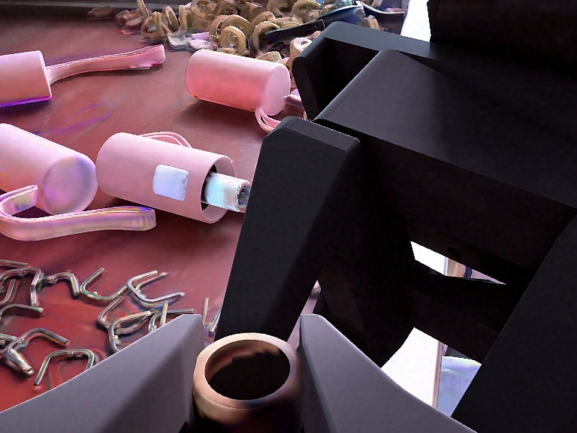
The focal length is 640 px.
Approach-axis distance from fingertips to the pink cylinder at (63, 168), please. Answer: The remaining forward travel before the fingers are even with the pink cylinder at (63, 168) is 199 millimetres.
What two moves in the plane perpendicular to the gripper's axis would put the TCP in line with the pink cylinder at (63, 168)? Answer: Aligning the claw with the pink cylinder at (63, 168) in the gripper frame takes 96 millimetres to the left and 42 millimetres down.
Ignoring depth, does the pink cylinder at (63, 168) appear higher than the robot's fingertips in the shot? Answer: Yes.
